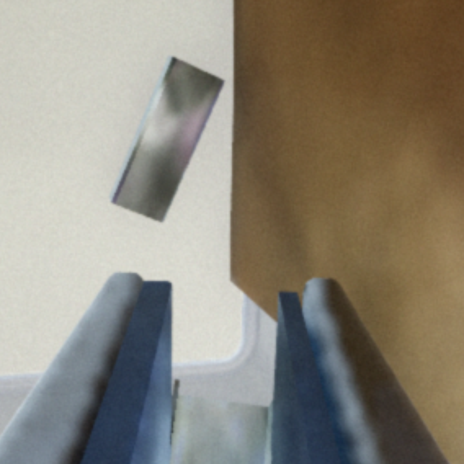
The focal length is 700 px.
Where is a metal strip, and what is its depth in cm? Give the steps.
Location: (178, 128)
Endpoints: (135, 212), (197, 66)
Apparent size = √((197 - 135)² + (212 - 66)²) = 159 px
True size ≈ 3.4 cm
Distance = focal length × true size / apparent size = 700 × 3.4 / 159 = 15.0 cm
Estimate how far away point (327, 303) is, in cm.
6.8
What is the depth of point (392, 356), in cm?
10.3
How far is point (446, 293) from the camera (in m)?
0.089
